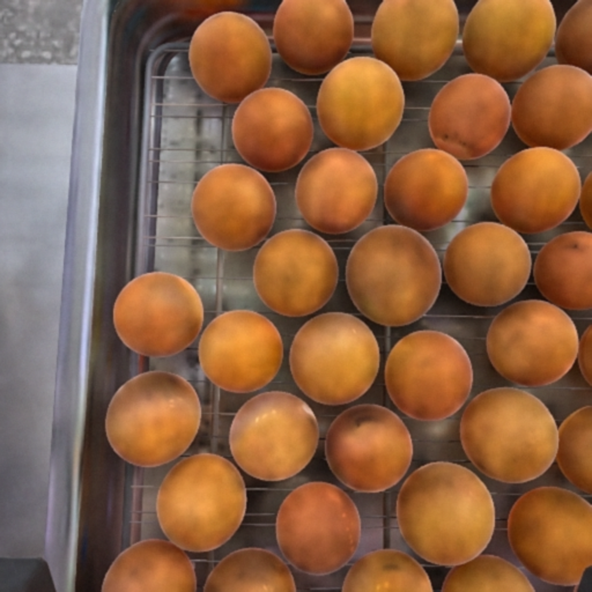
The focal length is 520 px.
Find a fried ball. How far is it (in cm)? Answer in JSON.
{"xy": [318, 520], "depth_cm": 20.3}
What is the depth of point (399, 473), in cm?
20.9
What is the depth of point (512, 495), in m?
0.244
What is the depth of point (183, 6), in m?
0.259
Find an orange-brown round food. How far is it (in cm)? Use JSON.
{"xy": [409, 288], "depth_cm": 20.7}
